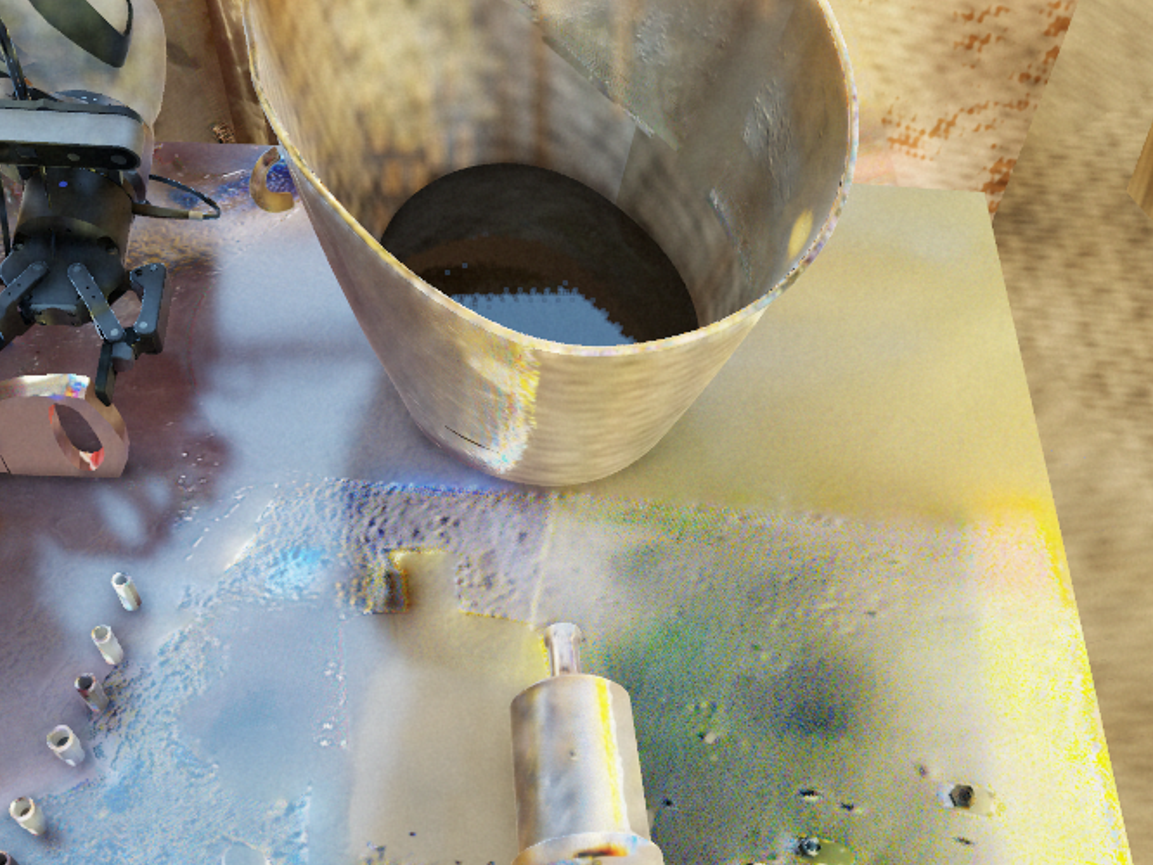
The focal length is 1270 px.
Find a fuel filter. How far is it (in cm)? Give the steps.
Location: (596, 829)
Edge pixels: (512, 769), (640, 769)
Size in the image = 640 − 512 = 128 px
Physical size ≈ 7.5 cm
Depth = focal length × physical size ÷ size in the image = 1270 × 7.5 ÷ 128 = 74.4 cm
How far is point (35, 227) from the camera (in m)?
0.861
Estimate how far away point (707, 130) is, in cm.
89.5
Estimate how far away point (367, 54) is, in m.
0.917
